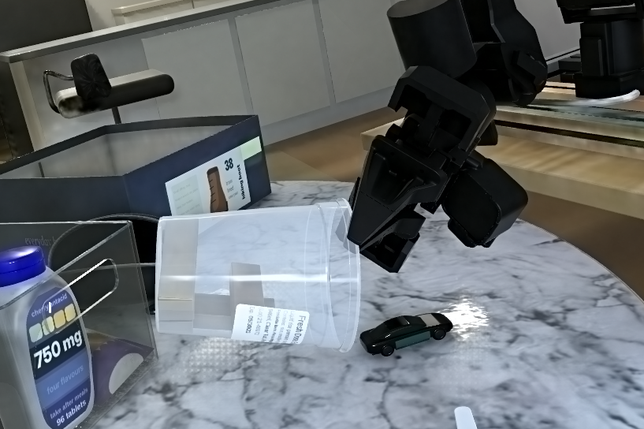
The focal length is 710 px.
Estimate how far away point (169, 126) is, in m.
1.090
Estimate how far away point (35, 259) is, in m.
0.498
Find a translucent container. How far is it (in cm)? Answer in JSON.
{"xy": [305, 298], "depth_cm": 48.7}
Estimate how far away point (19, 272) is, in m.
0.490
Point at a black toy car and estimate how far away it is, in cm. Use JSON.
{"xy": [387, 334], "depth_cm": 54.8}
